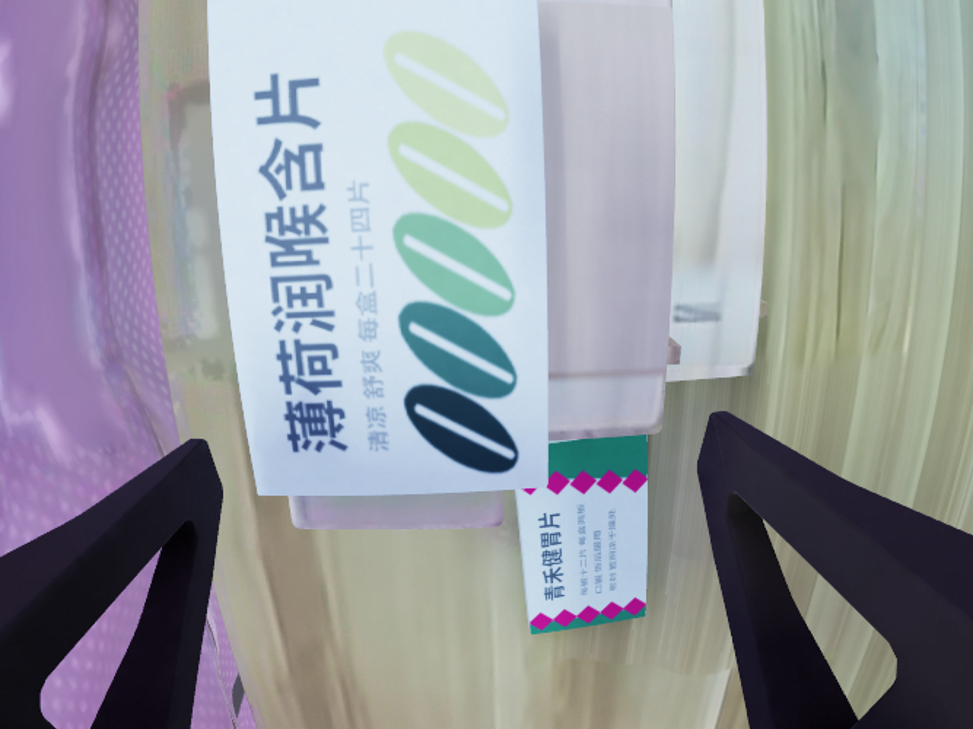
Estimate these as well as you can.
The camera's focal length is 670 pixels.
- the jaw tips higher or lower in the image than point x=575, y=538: higher
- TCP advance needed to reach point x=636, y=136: 14.2cm
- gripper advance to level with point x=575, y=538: 15.5cm
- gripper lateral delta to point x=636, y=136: 6.6cm to the right
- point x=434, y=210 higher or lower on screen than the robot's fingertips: higher
